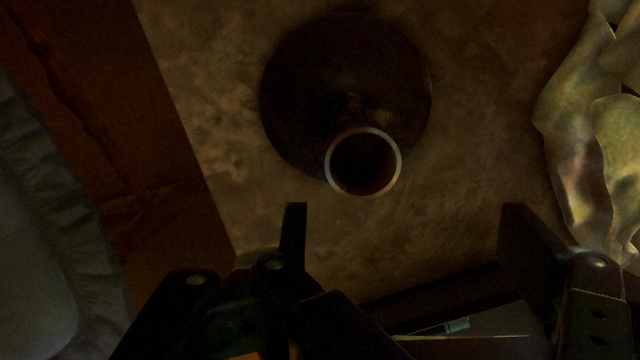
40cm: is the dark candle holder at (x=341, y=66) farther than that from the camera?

no

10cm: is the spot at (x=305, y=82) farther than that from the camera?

yes

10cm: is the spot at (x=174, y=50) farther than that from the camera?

yes

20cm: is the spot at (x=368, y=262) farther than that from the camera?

yes

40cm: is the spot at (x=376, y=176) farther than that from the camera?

no

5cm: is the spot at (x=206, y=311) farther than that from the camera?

yes

